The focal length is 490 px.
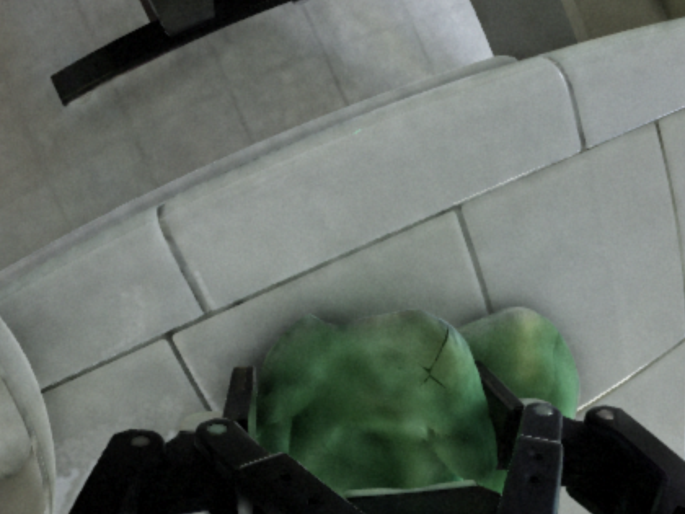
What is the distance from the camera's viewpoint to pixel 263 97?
3.332 feet

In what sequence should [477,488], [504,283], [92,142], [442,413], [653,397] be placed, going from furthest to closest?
[92,142], [653,397], [504,283], [442,413], [477,488]

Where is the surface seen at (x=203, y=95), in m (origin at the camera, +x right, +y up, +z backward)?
(-0.295, 0.355, -0.988)

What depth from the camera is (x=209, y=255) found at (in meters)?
0.153

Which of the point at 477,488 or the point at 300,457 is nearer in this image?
the point at 477,488

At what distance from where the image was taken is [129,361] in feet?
0.516

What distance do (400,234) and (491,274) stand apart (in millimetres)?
40

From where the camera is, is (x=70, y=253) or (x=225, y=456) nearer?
(x=225, y=456)

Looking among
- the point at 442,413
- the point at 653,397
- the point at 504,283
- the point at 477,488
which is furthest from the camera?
the point at 653,397

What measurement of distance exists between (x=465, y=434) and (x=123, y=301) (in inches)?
4.64

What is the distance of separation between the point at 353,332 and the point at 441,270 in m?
0.044

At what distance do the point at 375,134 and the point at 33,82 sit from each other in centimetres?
108.0

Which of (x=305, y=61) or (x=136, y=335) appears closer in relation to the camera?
(x=136, y=335)

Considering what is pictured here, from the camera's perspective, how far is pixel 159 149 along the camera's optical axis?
0.989 metres

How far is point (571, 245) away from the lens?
0.184 metres

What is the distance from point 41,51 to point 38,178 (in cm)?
29.9

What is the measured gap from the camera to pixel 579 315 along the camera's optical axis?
0.629 feet

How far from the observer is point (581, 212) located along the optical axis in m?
0.183

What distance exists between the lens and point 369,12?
1026 mm

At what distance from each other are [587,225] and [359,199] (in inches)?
3.90

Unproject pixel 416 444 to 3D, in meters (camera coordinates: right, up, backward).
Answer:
(0.026, -0.062, -0.153)

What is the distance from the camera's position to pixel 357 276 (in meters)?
0.168

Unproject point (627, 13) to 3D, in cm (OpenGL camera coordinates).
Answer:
(27.3, 23.1, -37.0)
